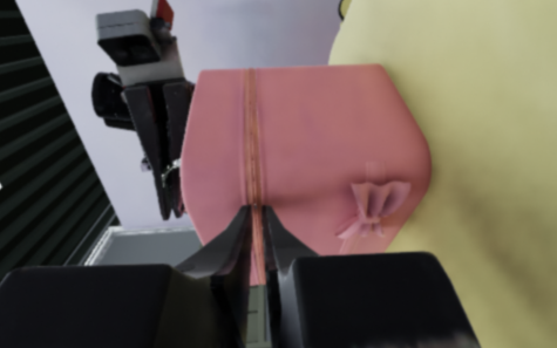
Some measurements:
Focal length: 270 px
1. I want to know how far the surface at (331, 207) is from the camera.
Around 16.4 centimetres.
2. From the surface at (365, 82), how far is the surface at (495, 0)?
Around 8.6 centimetres.
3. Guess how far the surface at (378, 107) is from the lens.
Around 16.8 centimetres.
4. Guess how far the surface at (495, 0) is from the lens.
Around 10.1 centimetres.
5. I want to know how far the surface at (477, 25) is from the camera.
Around 11.0 centimetres.
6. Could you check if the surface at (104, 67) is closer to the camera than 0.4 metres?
No.
